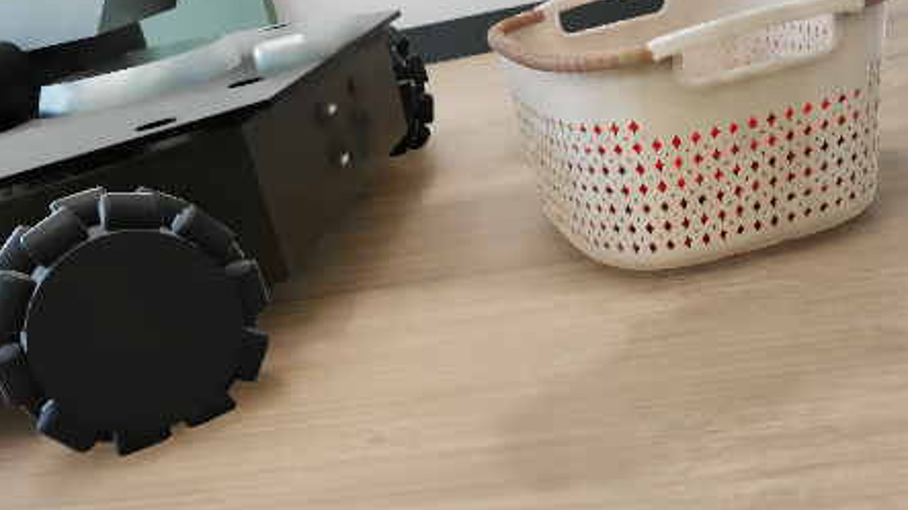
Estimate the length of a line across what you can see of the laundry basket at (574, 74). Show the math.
True size ≈ 23.7 cm
Opposite edges: (524, 148), (883, 76)
Apparent size = sqrt((883 - 524)^2 + (148 - 76)^2) = 366 px
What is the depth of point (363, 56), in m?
0.860
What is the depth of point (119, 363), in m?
0.527
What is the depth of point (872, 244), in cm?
59.0
